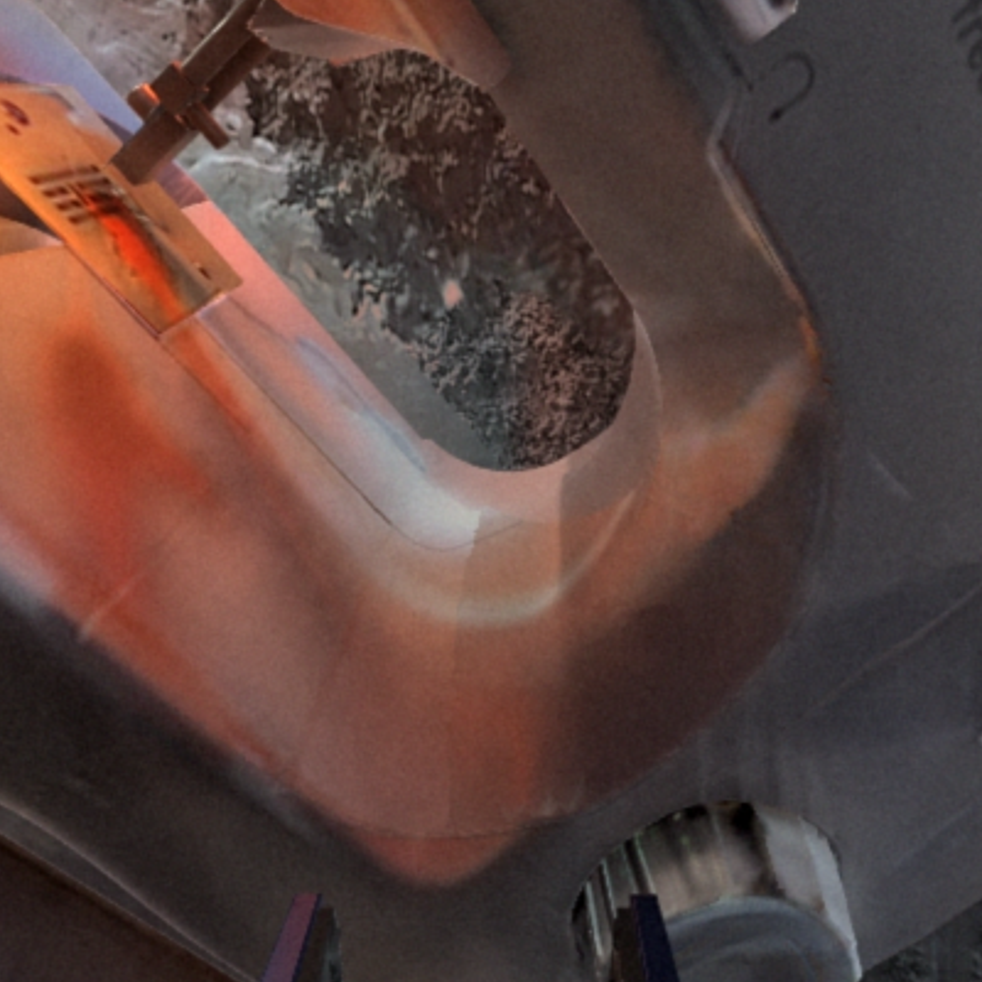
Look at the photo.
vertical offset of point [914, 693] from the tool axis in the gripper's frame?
1 millimeter up
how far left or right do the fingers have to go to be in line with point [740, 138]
41 millimeters to the right
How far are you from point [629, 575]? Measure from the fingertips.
97 millimeters
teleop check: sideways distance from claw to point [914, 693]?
95 millimeters to the right
